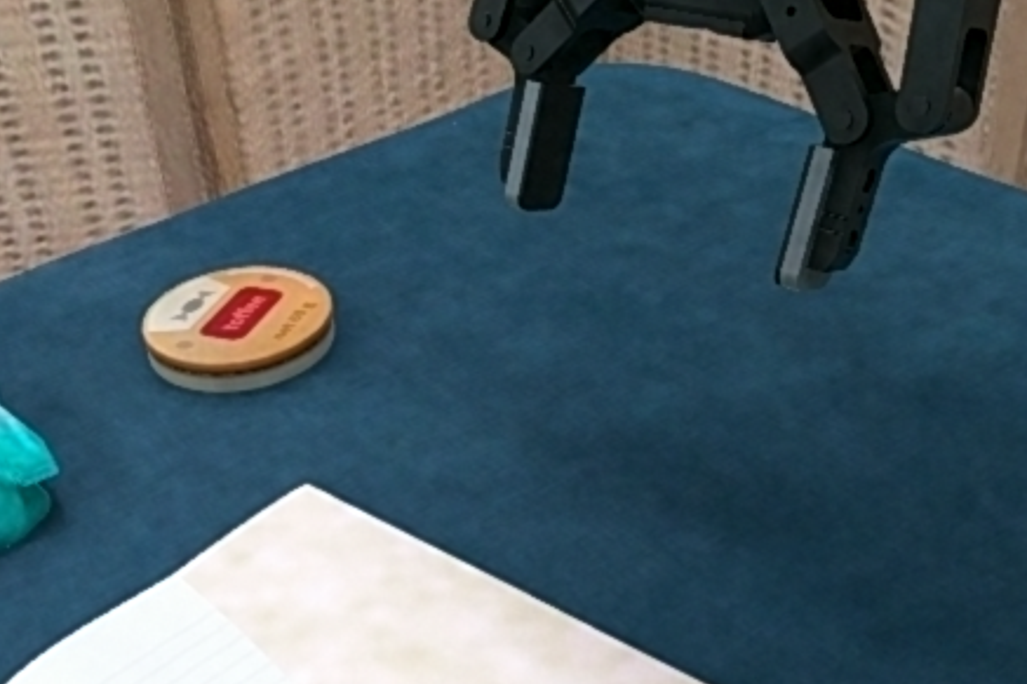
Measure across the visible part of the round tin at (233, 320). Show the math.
Physical size ~ 7.8 cm
Edges: (143, 339), (331, 301)
Apparent size = sqrt((331 - 143)**2 + (339 - 301)**2) = 192 px
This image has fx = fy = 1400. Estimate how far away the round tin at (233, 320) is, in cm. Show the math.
Depth = focal length * physical size / apparent size = 1400 * 7.8 / 192 = 56.9 cm
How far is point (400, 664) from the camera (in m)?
0.418
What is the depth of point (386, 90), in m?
1.210
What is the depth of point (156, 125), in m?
1.063
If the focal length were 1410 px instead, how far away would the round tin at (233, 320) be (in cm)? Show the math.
Depth = focal length * physical size / apparent size = 1410 * 7.8 / 192 = 57.3 cm
